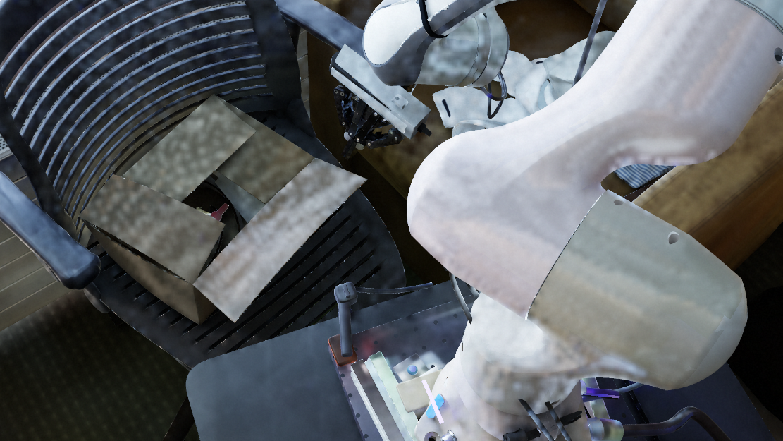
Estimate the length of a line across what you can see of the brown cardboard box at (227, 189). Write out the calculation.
Actual span ~ 32.6 cm
Edge pixels: (141, 284), (279, 134)
Span in the image = sqrt((279 - 141)**2 + (284 - 134)**2) = 204 px
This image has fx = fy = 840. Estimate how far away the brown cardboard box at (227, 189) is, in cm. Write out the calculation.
Distance from the camera = focal length * actual span / span in the image = 840 * 32.6 / 204 = 134.2 cm
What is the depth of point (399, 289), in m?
1.018
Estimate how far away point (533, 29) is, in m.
1.635
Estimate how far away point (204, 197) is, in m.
1.451
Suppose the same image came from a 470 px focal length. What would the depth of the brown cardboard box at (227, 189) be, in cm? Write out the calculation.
Distance from the camera = focal length * actual span / span in the image = 470 * 32.6 / 204 = 75.1 cm
